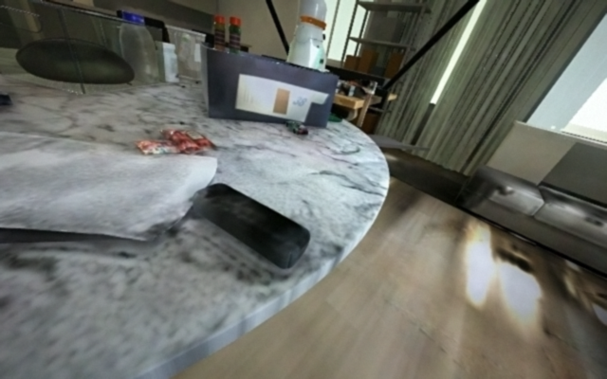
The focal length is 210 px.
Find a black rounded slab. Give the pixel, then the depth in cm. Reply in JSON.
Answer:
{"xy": [218, 204], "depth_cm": 17.3}

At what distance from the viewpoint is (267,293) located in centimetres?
13.7

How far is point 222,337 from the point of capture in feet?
0.383

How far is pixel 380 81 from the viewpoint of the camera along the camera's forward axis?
1362 millimetres

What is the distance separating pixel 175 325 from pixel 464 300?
142.2 centimetres

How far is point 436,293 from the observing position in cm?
110.0

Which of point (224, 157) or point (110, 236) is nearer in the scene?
point (110, 236)

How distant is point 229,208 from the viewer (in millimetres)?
171

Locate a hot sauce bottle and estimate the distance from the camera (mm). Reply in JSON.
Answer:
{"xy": [218, 46], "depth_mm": 535}

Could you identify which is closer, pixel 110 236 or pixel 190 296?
pixel 190 296

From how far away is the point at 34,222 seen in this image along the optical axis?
0.140 meters

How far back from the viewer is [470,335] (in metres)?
0.938

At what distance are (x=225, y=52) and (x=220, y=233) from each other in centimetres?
33.7

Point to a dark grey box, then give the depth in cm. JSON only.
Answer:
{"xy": [295, 99], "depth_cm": 45.6}

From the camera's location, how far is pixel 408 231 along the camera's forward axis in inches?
59.55

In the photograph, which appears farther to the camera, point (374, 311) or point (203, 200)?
point (374, 311)

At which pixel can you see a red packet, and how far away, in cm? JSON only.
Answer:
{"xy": [173, 135], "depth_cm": 28.8}

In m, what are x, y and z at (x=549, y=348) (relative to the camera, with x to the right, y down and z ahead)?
(1.119, 0.723, 0.963)

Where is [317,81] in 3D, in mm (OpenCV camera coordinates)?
(29, -233, 454)

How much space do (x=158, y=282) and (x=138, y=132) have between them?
26.3 cm

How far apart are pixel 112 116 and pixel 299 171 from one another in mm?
306
